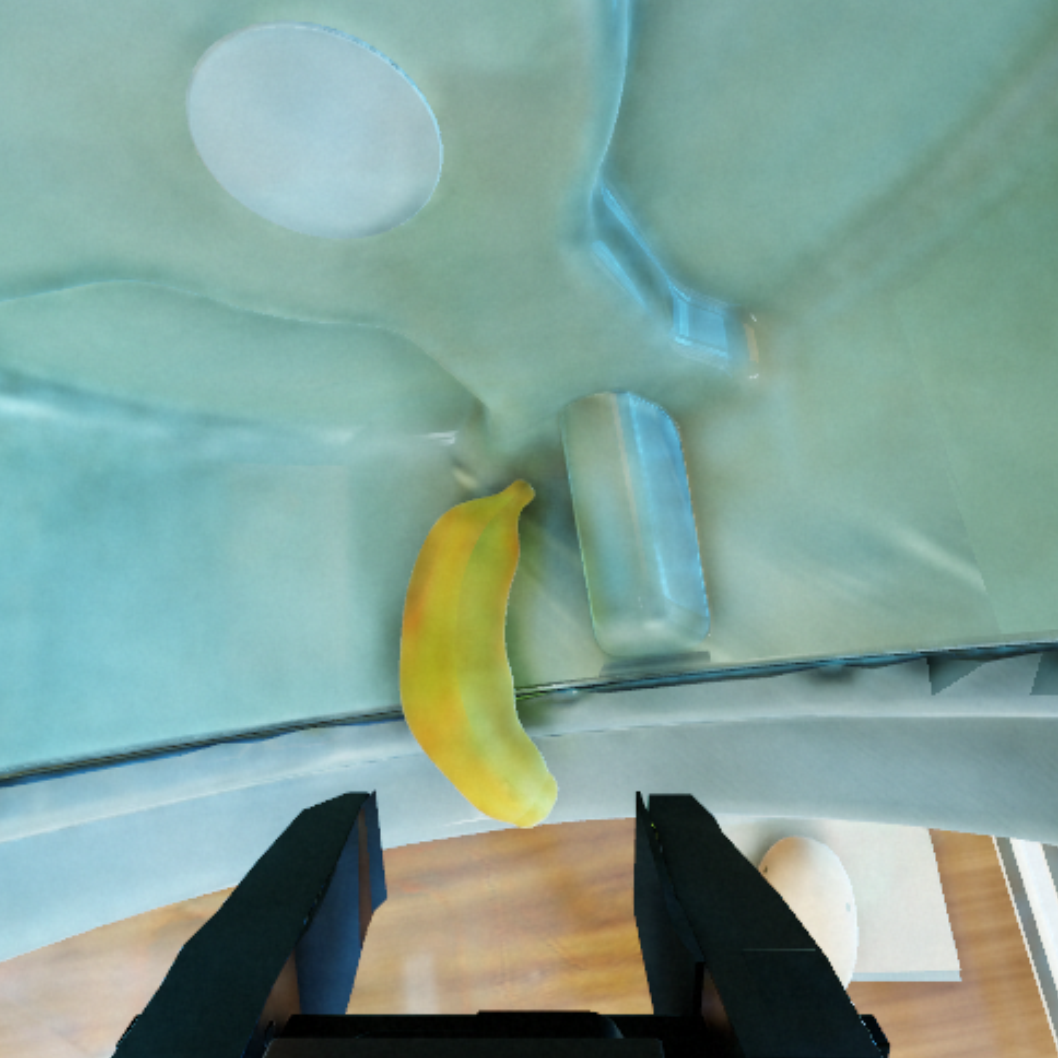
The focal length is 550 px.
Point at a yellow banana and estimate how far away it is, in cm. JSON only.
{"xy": [477, 538], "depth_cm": 14.4}
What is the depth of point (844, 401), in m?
0.124
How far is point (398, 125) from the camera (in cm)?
6.5
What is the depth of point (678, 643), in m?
0.143
